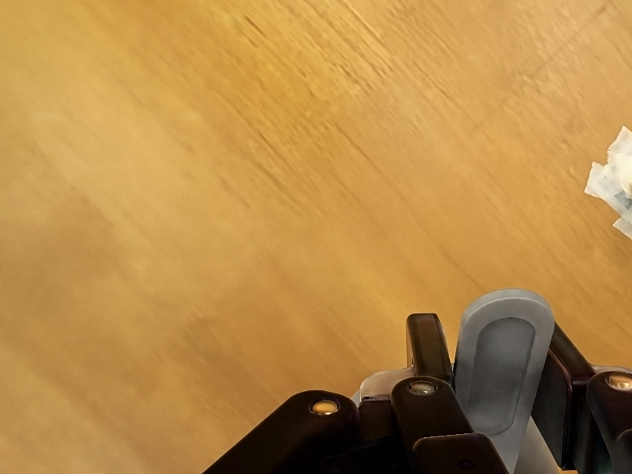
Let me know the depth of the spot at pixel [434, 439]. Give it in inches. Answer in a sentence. The depth of the spot at pixel [434, 439] is 3.9 inches.
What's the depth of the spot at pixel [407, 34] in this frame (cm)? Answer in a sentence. In this image, the depth of the spot at pixel [407, 34] is roughly 31.5 centimetres.
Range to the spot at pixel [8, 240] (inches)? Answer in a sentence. Measured from the camera, the spot at pixel [8, 240] is 13.5 inches away.
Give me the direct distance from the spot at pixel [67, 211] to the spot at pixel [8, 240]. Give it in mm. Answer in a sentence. Taking depth into account, the spot at pixel [67, 211] and the spot at pixel [8, 240] are 34 millimetres apart.
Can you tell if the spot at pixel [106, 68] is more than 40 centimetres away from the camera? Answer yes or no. No.
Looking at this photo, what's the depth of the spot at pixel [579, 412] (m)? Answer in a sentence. Seen from the camera, the spot at pixel [579, 412] lies at a depth of 0.130 metres.
